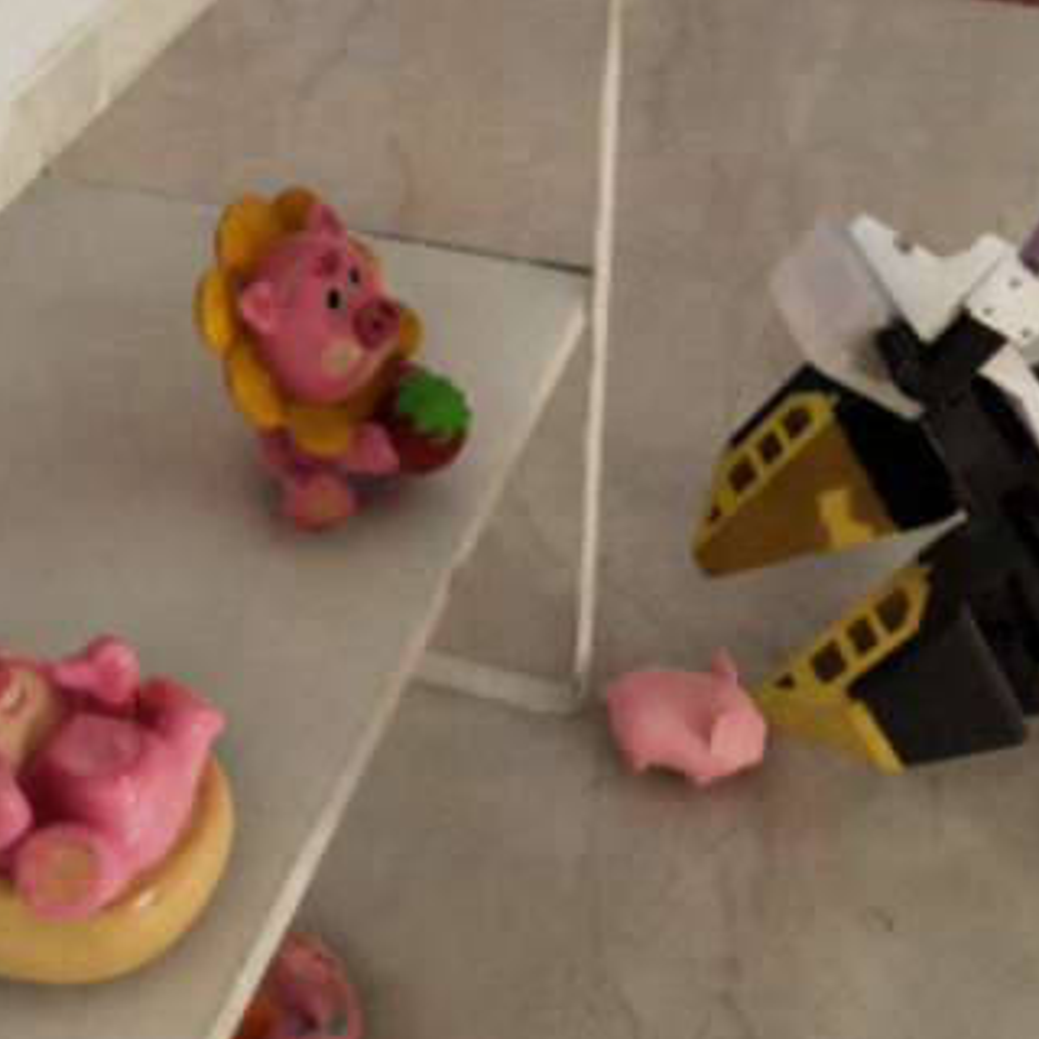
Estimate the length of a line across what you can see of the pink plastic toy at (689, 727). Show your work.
True size: about 3.4 cm
Opposite edges: (669, 669), (708, 779)
Size in pixels = sqrt((708 - 669)^2 + (779 - 669)^2) = 117 px
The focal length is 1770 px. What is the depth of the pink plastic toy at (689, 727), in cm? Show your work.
Depth = focal length * true size / size in pixels = 1770 * 3.4 / 117 = 51.4 cm
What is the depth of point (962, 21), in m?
0.914
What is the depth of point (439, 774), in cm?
52.8
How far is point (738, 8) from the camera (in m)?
0.927
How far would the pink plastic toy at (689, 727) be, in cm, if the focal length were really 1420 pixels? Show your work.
Depth = focal length * true size / size in pixels = 1420 * 3.4 / 117 = 41.3 cm
